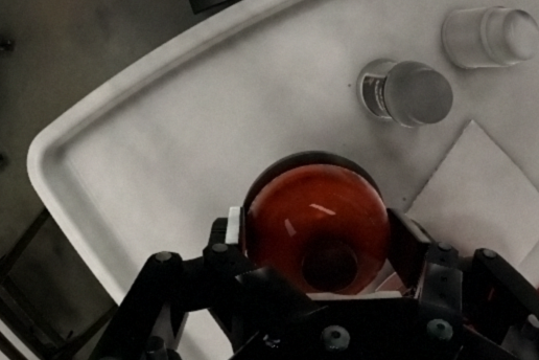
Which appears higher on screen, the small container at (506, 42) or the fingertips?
In the 2D image, the small container at (506, 42) appears higher than the fingertips.
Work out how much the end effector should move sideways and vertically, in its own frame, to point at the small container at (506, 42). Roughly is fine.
You'd move 11cm right and 10cm up.
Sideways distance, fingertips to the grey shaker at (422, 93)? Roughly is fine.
5cm right, roughly.
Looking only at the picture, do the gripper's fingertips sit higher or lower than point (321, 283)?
The gripper's fingertips are higher in the picture.
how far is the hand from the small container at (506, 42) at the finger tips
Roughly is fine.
15cm in a straight line.
